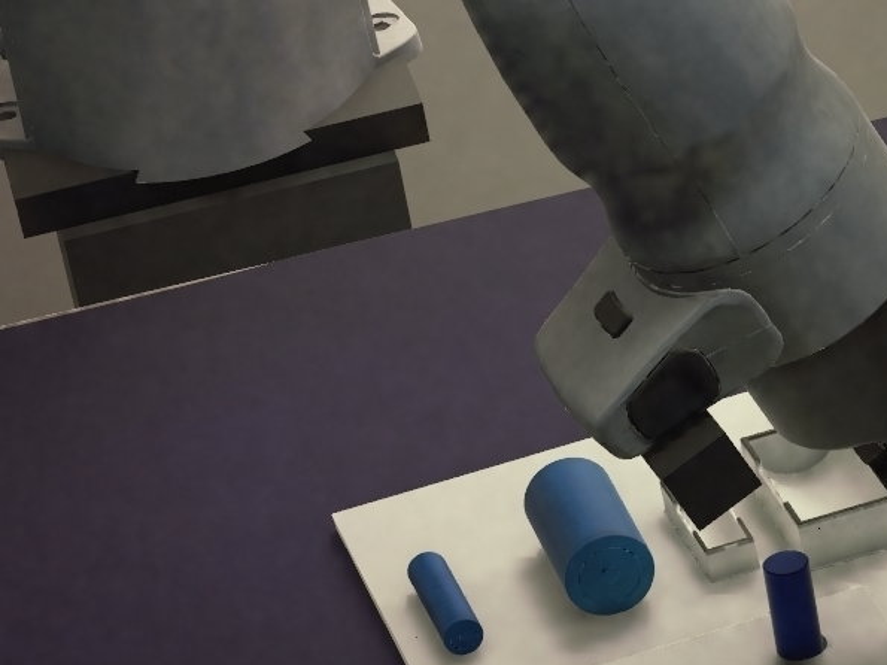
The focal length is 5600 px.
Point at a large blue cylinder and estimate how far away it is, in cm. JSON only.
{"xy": [597, 540], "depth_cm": 195.0}
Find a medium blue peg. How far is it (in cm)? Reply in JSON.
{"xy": [793, 579], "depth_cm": 188.5}
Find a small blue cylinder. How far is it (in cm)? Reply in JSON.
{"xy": [434, 583], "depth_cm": 197.4}
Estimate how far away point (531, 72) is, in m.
1.70
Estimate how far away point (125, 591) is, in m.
2.04
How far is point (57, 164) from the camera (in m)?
2.29
